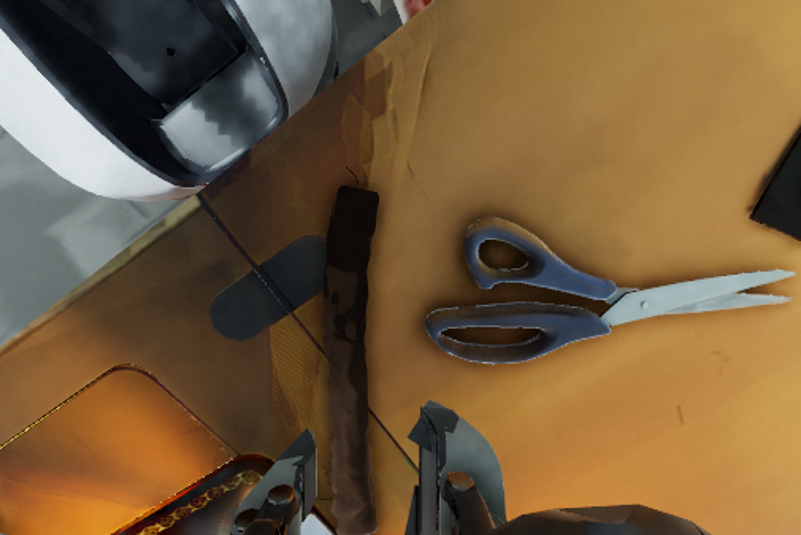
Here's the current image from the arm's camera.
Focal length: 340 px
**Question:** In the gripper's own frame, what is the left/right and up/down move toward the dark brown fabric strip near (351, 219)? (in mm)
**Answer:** left: 7; up: 107

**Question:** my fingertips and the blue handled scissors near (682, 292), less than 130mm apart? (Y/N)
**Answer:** N

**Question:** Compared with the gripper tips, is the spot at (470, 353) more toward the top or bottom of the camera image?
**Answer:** top

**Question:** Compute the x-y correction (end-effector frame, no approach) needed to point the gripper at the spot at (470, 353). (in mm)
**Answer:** right: 58; up: 35

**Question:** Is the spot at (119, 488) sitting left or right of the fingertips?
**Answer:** left

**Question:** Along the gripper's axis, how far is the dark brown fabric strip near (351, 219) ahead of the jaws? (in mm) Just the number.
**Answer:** 21

